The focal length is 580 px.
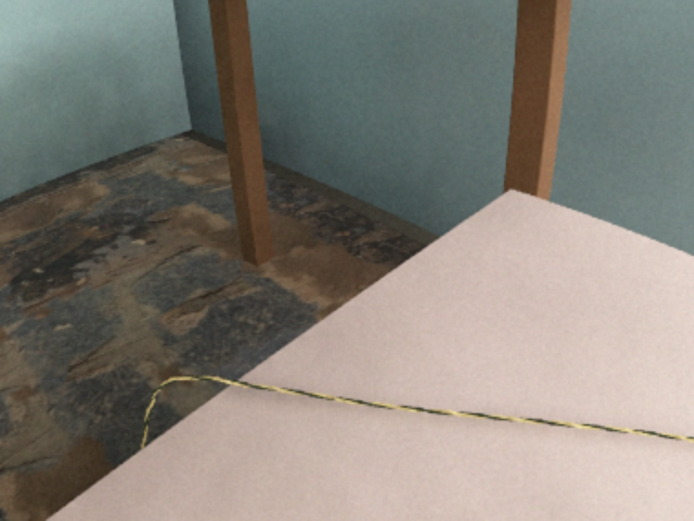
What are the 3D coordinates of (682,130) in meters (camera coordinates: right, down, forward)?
(0.620, -0.264, 0.943)

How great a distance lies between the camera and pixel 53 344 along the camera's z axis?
4.018 ft

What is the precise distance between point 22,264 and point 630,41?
5.527 feet

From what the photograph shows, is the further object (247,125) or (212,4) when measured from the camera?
(247,125)

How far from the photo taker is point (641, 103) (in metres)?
0.99

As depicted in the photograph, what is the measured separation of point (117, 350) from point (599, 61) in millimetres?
1176

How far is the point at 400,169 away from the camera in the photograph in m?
1.60

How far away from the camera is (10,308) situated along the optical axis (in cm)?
137.1

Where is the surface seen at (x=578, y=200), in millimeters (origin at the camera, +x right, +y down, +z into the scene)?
(499, -143, 1188)

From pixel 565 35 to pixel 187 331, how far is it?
95.9 cm

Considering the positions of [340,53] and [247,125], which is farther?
[340,53]

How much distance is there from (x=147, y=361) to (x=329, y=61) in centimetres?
101.0

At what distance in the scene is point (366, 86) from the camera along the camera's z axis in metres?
1.58

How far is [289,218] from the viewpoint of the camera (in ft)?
5.57

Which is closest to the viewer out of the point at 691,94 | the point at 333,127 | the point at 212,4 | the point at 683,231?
the point at 691,94

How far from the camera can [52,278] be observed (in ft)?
4.87

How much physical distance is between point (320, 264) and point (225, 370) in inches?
17.12

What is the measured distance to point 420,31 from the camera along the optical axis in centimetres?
135.1

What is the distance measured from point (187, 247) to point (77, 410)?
0.64 m

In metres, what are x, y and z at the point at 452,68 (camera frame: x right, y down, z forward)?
(0.249, -0.465, 1.325)

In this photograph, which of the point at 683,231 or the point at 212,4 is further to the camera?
the point at 212,4

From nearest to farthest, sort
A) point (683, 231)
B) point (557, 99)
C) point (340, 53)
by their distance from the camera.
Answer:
point (557, 99), point (683, 231), point (340, 53)

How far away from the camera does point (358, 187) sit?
69.84 inches
